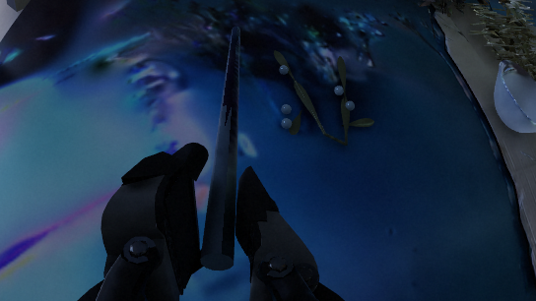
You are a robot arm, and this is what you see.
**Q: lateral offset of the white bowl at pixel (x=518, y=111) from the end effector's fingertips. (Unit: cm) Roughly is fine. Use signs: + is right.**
37

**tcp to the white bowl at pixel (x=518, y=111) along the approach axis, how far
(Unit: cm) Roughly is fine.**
13

